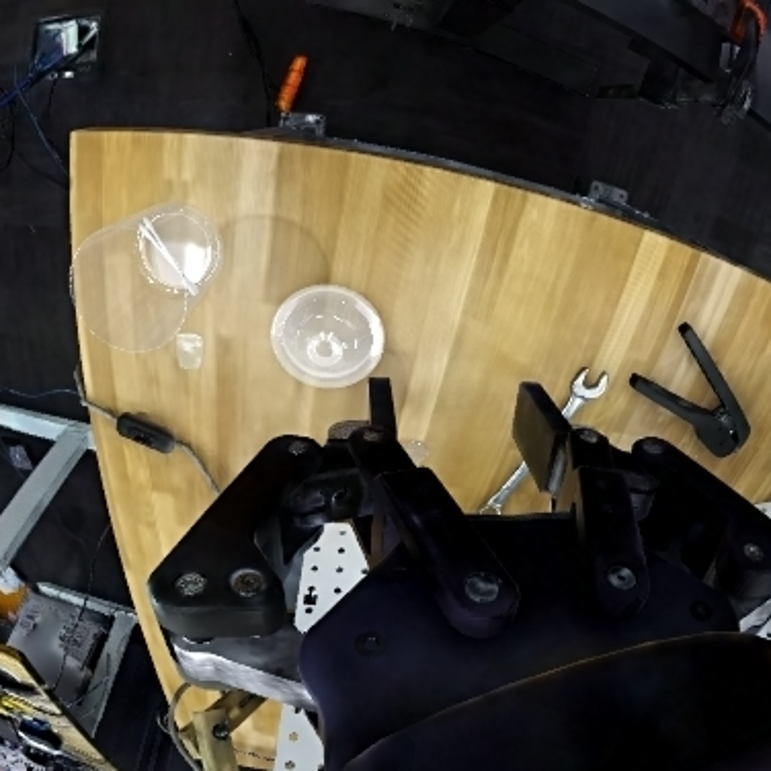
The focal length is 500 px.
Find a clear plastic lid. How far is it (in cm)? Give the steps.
Location: (308, 341)
Edge pixels: (271, 336), (385, 336)
Size in the image = 385 - 271 = 114 px
Physical size ≈ 9.3 cm
Distance = focal length * physical size / size in the image = 500 * 9.3 / 114 = 40.8 cm
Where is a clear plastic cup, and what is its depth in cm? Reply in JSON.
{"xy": [140, 300], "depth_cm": 36.2}
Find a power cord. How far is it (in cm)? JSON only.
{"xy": [154, 435], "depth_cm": 45.8}
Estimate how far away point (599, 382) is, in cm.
41.2
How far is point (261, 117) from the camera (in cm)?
94.8
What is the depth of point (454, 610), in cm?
6.9
